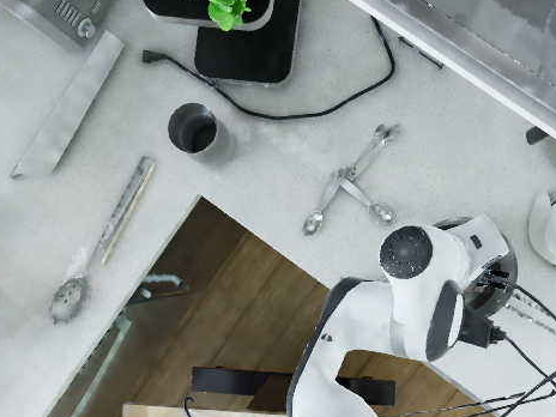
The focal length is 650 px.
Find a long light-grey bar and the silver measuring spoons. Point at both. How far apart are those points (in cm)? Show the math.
Long light-grey bar: pixel (61, 119), depth ≈ 120.1 cm
Silver measuring spoons: pixel (312, 225), depth ≈ 117.7 cm
Gap in the image plane ≈ 50.0 cm
Depth gap = 120.1 − 117.7 = 2.4 cm
Straight-line distance = √(gap in the image plane² + depth gap²) = √(50.0² + 2.4²) = 50.1 cm
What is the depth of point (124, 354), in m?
1.592
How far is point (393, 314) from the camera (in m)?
0.842
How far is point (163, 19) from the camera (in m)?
0.882
